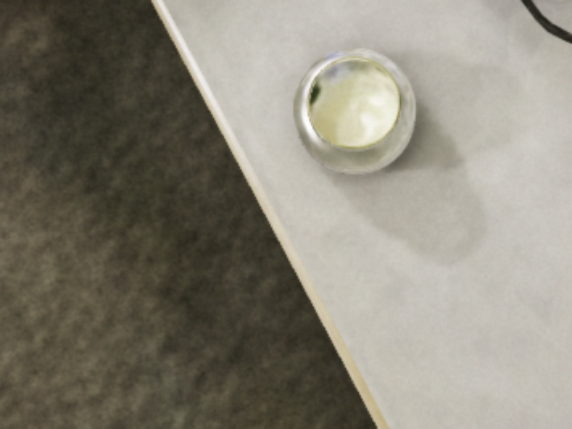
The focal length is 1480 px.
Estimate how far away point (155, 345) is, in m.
1.407
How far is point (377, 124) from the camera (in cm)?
94.9
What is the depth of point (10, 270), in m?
1.402
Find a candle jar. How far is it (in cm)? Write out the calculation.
Position in the image: (358, 102)
Opposite edges: (354, 48), (354, 173)
Size in the image = 173 - 48 = 125 px
Physical size ~ 8.1 cm
Distance from the camera = focal length * physical size / size in the image = 1480 * 8.1 / 125 = 95.9 cm
